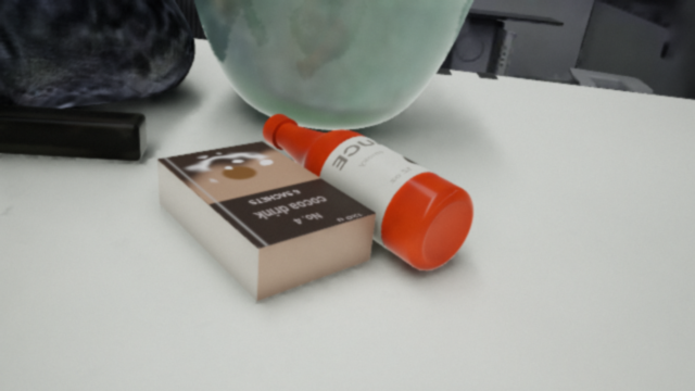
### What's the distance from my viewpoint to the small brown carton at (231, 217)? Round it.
Estimated at 18 cm.

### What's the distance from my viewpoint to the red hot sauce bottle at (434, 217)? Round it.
Estimated at 19 cm.

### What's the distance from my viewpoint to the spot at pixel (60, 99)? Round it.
Estimated at 29 cm.

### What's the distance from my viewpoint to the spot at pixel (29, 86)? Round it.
Estimated at 26 cm.

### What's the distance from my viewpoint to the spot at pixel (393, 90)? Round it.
Estimated at 29 cm.

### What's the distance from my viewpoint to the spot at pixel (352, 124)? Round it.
Estimated at 31 cm.

